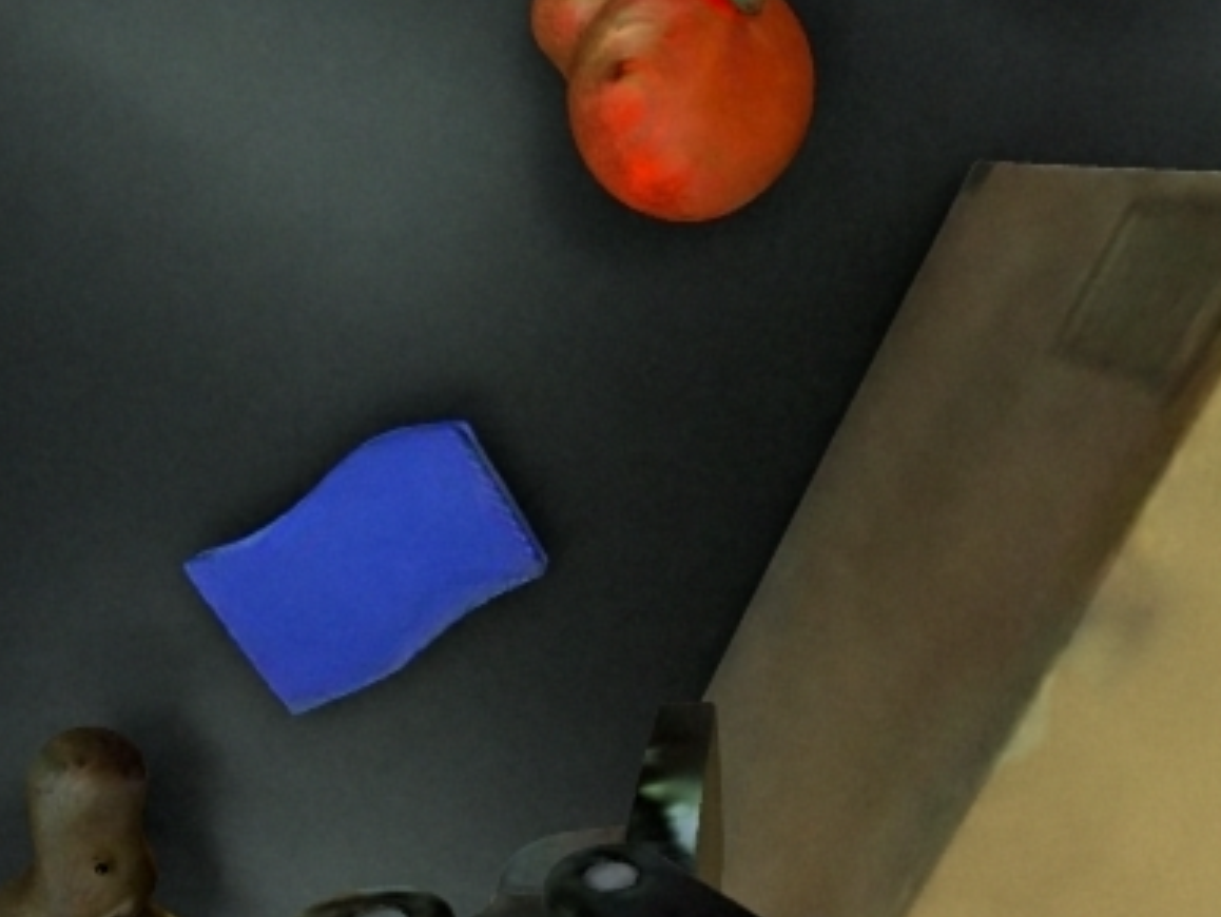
Input: Okay, and how long is the blue sponge @ (371, 532), in centimeters? Number only.
Output: 11.7
Input: Would the blue sponge @ (371, 532) go between two walls 10 centimetres apart?
Output: Yes.
Input: Which is further into the scene, the red radish plush @ (687, 45) or the blue sponge @ (371, 532)?
Output: blue sponge
Input: Compute the norm of the vector from the blue sponge @ (371, 532) to the red radish plush @ (687, 45). Give it in centimeters. Number only.
Output: 20.5
